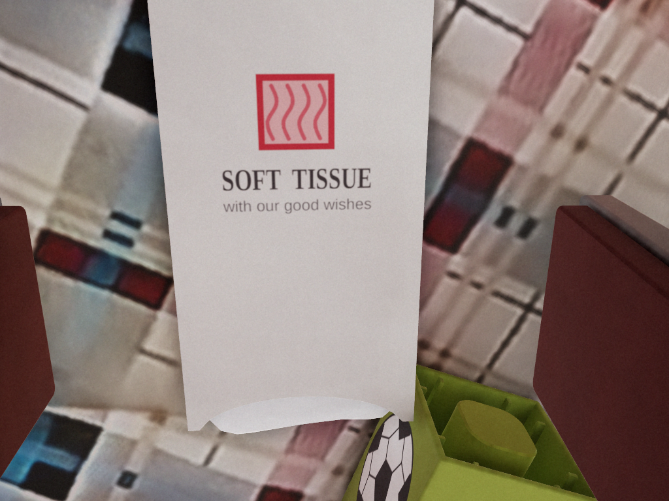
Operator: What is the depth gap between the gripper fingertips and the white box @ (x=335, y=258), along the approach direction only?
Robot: 1.3 inches
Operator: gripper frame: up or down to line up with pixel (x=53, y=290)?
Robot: down
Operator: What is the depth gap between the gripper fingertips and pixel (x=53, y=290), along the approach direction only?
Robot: 2.0 inches
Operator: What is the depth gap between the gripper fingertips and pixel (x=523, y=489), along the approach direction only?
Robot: 0.8 inches
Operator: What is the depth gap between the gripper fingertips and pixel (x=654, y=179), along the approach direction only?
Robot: 2.1 inches
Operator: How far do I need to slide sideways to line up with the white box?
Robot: 0.2 inches right
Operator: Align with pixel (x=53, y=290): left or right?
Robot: left
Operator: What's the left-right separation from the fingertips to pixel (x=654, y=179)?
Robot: 2.7 inches right
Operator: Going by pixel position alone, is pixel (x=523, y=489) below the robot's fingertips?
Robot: yes
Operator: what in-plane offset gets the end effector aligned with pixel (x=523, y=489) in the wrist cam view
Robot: 1.5 inches right and 1.8 inches down
